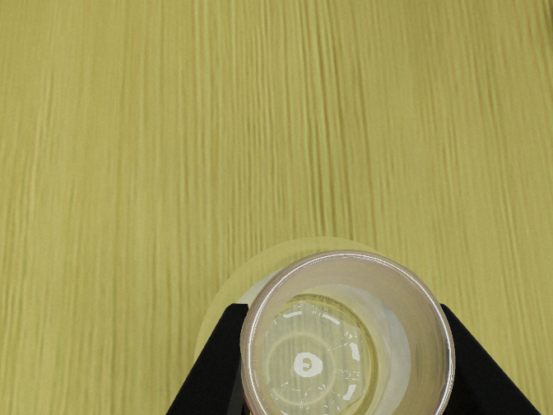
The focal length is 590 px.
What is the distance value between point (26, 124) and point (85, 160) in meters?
0.043

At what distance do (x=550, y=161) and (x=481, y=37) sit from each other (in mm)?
86

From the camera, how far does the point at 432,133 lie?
0.336m

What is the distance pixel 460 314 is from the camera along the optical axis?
30.8 cm

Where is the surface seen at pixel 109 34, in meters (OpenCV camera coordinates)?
(-0.101, -0.106, 0.360)

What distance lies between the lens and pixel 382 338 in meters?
0.231

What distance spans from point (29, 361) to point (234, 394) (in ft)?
0.887

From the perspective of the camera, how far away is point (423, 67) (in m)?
0.347

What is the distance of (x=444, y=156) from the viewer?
0.332 metres

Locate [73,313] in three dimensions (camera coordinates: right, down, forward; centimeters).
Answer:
(-10.7, 5.6, 31.5)

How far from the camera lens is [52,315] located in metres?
0.315

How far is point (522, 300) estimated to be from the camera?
1.013ft

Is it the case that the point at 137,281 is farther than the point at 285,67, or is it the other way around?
the point at 285,67

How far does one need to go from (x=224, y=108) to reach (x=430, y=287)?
0.154 metres

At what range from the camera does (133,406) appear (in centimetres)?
30.1

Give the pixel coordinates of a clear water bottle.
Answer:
(327, 344)

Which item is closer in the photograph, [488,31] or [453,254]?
[453,254]

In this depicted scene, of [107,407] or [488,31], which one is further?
[488,31]
